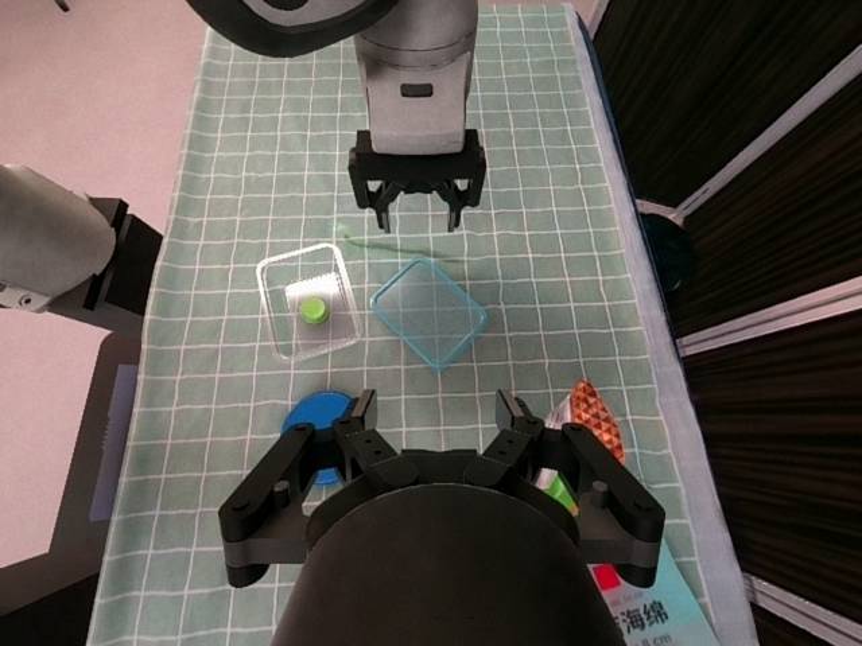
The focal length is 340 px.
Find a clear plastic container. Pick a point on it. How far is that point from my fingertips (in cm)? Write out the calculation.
Where the fingertips would meet: pixel (436, 404), depth ≈ 20.5 cm
Clear plastic container: pixel (291, 273), depth ≈ 46.3 cm
Ahead = object depth - fingertip depth = 46.3 - 20.5 = 25.8 cm
Right of the fingertips ≈ -19.5 cm
Down from the fingertips ≈ -11.6 cm
Straight-line distance = √(ahead² + right² + down²) = √(25.8² + (-19.5)² + (-11.6)²) = 34.4 cm
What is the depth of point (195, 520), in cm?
38.9
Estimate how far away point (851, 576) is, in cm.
54.1
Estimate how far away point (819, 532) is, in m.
0.581
